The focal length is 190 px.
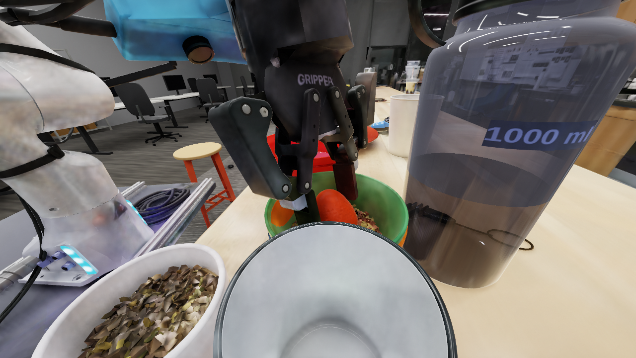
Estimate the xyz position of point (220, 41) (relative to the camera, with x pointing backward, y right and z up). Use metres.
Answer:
(-0.157, -0.080, 0.113)

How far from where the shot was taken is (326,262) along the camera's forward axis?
0.111 m

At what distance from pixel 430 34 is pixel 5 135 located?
534mm

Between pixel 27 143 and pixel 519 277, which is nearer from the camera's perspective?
pixel 519 277

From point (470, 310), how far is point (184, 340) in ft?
0.619

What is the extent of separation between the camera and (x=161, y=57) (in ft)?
0.476

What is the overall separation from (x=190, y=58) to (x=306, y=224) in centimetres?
15.7

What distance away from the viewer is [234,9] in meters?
0.118

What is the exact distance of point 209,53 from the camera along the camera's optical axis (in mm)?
153

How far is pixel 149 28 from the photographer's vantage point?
12.1cm

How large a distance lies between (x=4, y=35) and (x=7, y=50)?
0.064 ft

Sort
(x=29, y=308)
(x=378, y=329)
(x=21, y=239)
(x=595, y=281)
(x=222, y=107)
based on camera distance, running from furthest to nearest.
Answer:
(x=21, y=239)
(x=29, y=308)
(x=595, y=281)
(x=378, y=329)
(x=222, y=107)

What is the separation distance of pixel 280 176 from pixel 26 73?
0.483m

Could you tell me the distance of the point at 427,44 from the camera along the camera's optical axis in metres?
0.120

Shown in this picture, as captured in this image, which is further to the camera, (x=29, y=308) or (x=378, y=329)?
(x=29, y=308)

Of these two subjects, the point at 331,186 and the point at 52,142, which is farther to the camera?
the point at 52,142

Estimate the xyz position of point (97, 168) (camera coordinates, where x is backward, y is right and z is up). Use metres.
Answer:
(-0.374, -0.433, 0.020)

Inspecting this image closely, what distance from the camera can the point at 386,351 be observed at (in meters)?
0.110

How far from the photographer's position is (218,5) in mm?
129

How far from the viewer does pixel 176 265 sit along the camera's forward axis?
0.143m

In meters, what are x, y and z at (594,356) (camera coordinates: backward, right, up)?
(-0.120, 0.174, -0.111)

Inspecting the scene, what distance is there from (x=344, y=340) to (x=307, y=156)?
12.7cm

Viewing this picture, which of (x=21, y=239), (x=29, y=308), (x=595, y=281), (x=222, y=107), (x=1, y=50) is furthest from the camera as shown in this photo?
(x=21, y=239)
